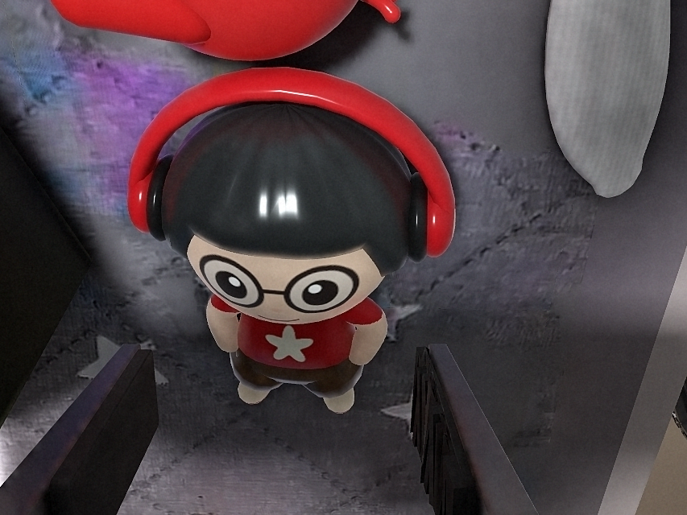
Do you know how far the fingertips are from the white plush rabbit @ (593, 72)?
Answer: Approximately 9.5 centimeters
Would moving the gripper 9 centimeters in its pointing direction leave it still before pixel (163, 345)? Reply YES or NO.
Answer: NO
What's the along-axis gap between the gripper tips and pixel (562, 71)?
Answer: Approximately 1.2 centimeters
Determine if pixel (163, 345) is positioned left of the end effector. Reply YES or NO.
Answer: YES
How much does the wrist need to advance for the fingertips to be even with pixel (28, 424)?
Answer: Approximately 5.5 centimeters
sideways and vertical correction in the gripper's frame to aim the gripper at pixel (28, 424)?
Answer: 8.8 centimeters left; 4.4 centimeters down
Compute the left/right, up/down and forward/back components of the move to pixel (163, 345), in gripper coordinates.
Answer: 4.0 centimeters left; 1.2 centimeters down; 4.9 centimeters forward
